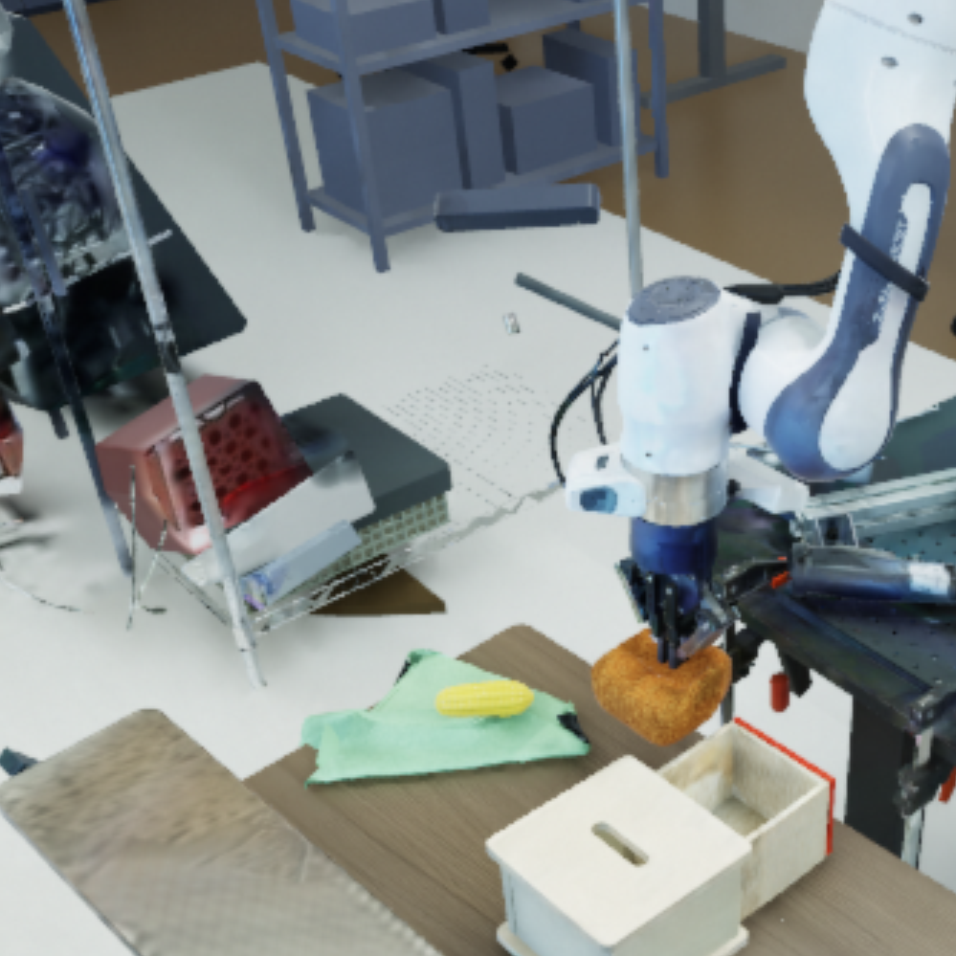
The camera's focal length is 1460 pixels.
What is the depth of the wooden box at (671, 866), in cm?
117.2
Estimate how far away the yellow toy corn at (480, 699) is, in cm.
139.9
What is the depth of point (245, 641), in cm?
250.4
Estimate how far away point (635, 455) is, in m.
1.141
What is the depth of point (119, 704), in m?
2.562
